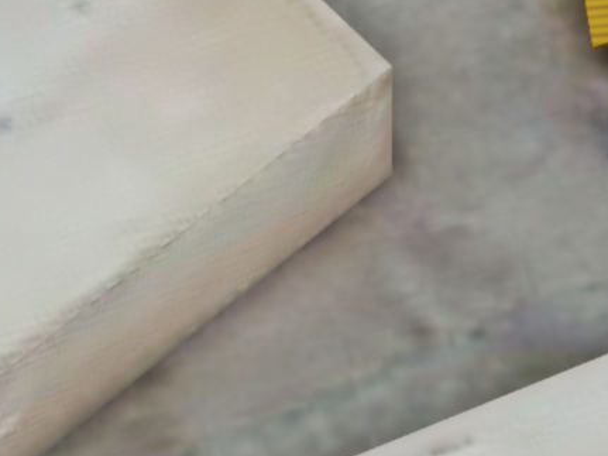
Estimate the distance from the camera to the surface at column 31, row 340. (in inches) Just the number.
20.4
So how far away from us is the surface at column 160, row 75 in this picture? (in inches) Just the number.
21.4
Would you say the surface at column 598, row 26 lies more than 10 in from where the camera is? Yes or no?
yes
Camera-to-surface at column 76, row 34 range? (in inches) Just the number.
21.6
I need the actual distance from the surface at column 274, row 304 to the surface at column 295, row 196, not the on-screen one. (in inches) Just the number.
0.8
